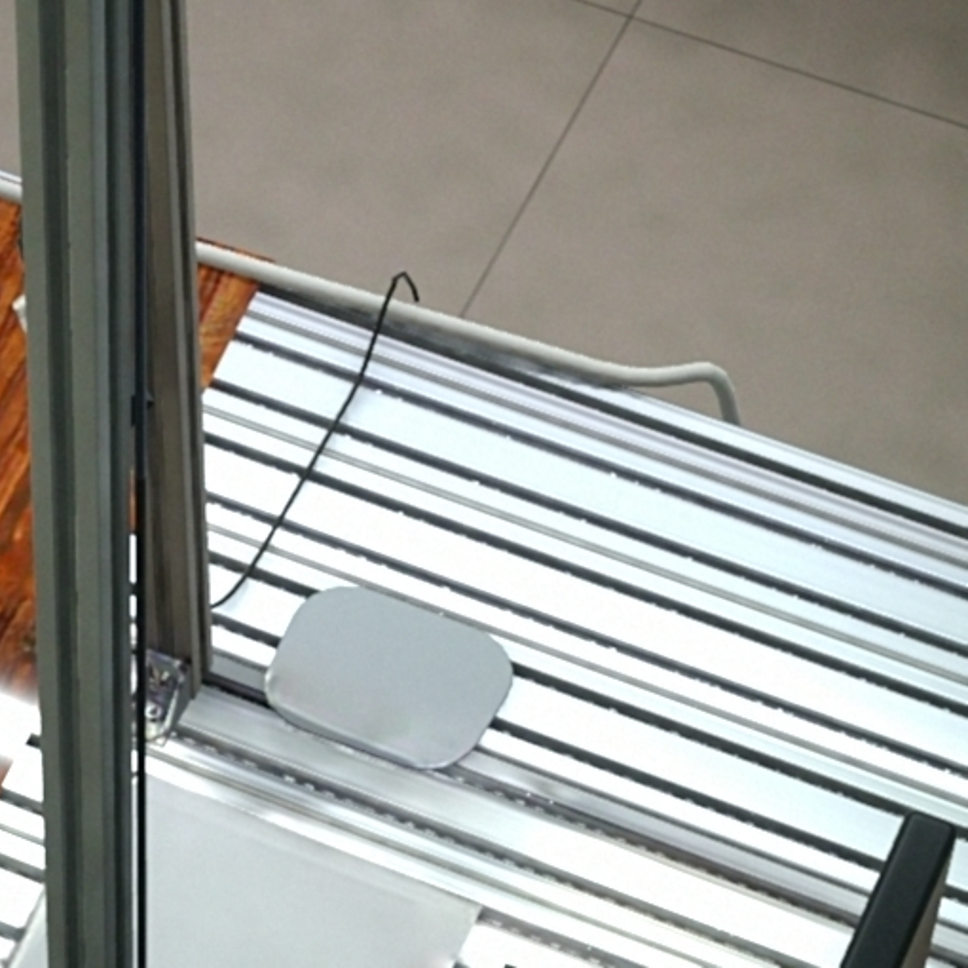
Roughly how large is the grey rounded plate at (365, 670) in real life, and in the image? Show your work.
True span ≈ 13.1 cm
Edge pixels: (281, 639), (493, 718)
Apparent span = √((493 − 281)² + (718 − 639)²) = 226 px
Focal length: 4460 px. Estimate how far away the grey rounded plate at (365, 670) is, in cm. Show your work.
Distance = focal length × true span / apparent span = 4460 × 13.1 / 226 = 258.5 cm
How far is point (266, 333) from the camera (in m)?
2.705
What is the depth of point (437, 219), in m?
3.778
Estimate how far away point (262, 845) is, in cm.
246.1
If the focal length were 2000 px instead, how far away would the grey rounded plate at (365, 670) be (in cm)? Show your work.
Distance = focal length × true span / apparent span = 2000 × 13.1 / 226 = 115.9 cm
